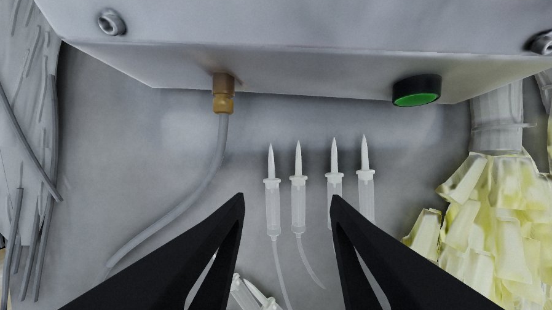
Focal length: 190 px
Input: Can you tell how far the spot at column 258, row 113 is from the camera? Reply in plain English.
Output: The distance between the lens and the spot at column 258, row 113 is 16.6 centimeters.
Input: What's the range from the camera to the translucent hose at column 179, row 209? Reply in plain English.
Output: From the lens, the translucent hose at column 179, row 209 is about 14.7 centimeters away.
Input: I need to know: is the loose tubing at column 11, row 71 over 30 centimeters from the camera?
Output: no
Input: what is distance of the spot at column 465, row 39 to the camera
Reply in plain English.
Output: The spot at column 465, row 39 has a depth from the camera of 8.8 centimeters.
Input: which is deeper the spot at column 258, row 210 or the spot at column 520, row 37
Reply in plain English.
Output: From the camera's viewpoint, the farther of the spot at column 258, row 210 and the spot at column 520, row 37 is the spot at column 258, row 210.
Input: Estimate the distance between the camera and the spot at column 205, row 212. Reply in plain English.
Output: The distance between the lens and the spot at column 205, row 212 is 17.1 centimeters.
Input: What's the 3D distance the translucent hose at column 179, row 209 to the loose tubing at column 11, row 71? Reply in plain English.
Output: The actual distance between the translucent hose at column 179, row 209 and the loose tubing at column 11, row 71 is close to 17.2 centimeters.
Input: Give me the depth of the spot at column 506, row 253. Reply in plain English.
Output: The spot at column 506, row 253 is at a depth of 12.1 centimeters.
